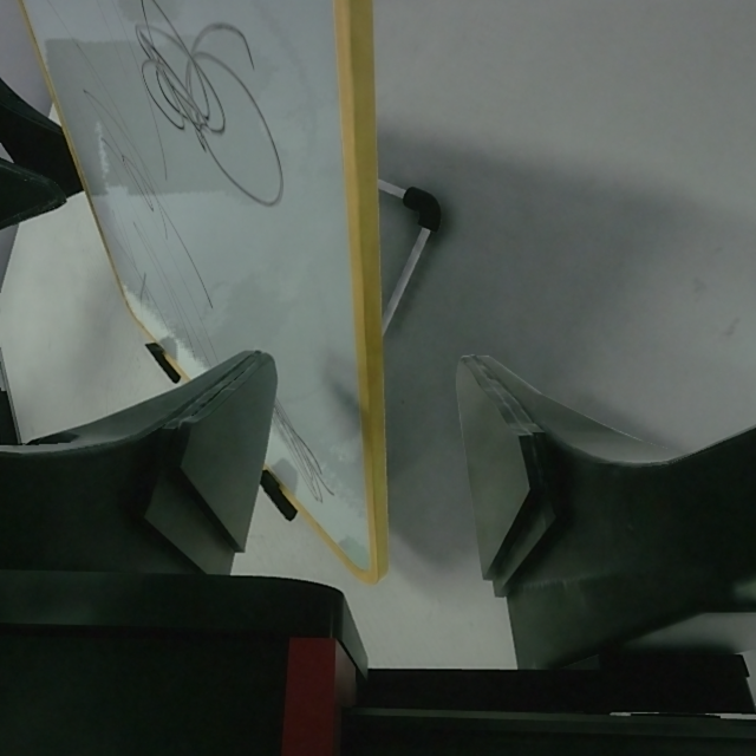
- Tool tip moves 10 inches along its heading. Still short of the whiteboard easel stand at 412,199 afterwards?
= no
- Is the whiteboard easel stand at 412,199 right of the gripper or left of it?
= right
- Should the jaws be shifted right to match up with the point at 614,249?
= yes
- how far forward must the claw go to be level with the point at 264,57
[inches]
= 1.6
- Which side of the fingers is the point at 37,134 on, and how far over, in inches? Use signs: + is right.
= -8.7
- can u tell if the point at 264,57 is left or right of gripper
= left
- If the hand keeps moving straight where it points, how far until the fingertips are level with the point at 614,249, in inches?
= 2.1
